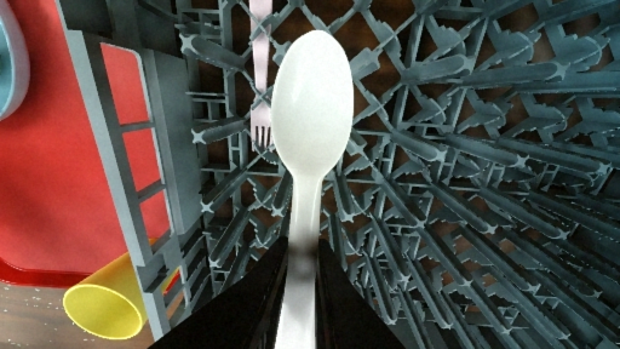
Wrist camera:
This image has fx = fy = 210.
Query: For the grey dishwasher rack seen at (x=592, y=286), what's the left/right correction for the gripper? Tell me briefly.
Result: Probably 0.236 metres to the right.
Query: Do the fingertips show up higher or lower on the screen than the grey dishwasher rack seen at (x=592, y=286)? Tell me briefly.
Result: In the picture, the fingertips appear higher than the grey dishwasher rack seen at (x=592, y=286).
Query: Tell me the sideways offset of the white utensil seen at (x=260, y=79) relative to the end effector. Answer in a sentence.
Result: My estimate is 0.044 metres to the left.
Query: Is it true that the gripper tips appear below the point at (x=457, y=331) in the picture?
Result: No.
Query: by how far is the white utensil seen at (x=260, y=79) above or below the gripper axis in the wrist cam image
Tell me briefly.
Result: 0.069 metres up relative to the gripper axis.
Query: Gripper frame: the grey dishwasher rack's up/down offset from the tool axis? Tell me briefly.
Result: Just 0.086 metres down.
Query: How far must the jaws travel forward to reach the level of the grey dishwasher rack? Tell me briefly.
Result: 0.053 metres ahead.
